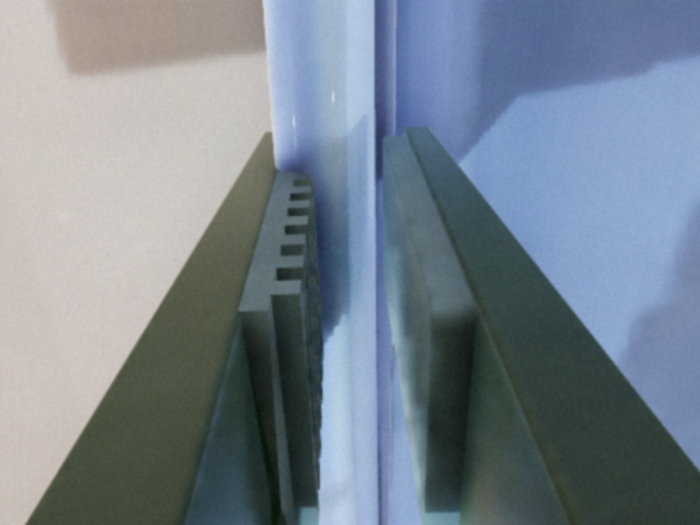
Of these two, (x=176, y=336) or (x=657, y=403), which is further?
(x=657, y=403)

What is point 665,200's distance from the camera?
0.12 m

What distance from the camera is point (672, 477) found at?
2.5 centimetres

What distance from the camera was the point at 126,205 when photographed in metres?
0.12

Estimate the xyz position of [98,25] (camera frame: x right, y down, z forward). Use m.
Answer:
(-0.047, -0.044, 0.107)

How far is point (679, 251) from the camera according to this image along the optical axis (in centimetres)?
13.2

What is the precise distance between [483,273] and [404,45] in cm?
6.4

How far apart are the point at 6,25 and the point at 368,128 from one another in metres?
0.07

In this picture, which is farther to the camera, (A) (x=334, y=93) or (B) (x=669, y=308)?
(B) (x=669, y=308)

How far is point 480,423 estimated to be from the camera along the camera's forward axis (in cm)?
3.9

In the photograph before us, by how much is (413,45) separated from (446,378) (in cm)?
6.9

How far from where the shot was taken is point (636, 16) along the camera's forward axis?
0.338 feet

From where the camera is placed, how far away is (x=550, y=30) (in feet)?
0.33

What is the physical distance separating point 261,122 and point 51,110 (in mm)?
41

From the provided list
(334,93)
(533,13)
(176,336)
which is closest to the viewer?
(176,336)

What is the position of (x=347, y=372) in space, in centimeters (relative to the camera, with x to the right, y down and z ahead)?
(0.0, 1.5, 7.9)

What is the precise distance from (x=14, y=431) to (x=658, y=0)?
6.60 inches

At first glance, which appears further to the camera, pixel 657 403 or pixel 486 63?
pixel 657 403

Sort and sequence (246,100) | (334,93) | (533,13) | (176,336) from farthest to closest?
(246,100) → (533,13) → (334,93) → (176,336)

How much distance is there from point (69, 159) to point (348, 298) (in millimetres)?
74

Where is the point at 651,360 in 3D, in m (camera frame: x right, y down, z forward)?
(0.078, 0.025, 0.146)

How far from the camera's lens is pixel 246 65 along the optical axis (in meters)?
0.12

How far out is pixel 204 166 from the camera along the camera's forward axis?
4.86 inches
